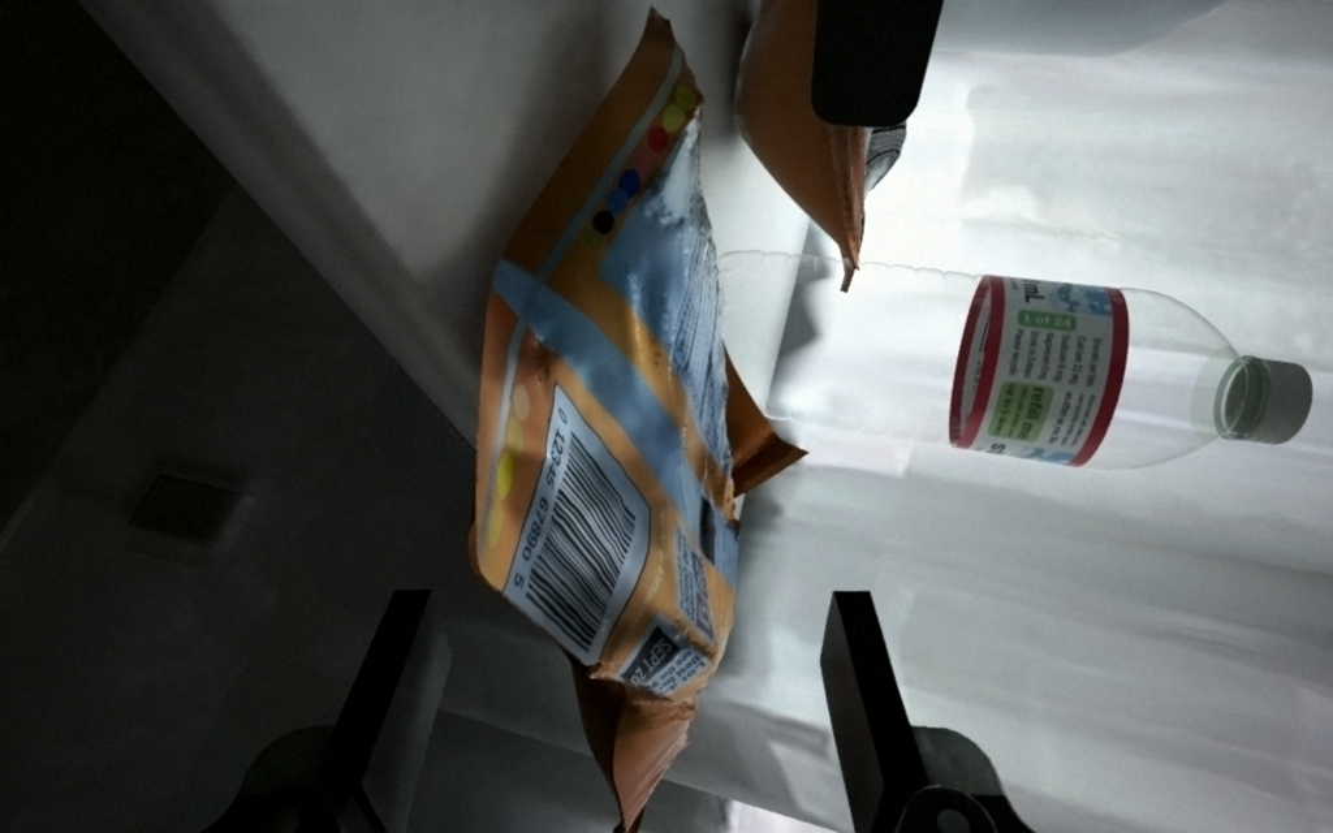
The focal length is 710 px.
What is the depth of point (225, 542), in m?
0.661
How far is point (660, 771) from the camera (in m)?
0.166
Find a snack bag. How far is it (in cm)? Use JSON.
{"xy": [600, 297], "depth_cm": 11.7}
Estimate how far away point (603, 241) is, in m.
0.122
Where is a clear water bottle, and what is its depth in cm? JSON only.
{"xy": [906, 339], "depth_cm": 22.9}
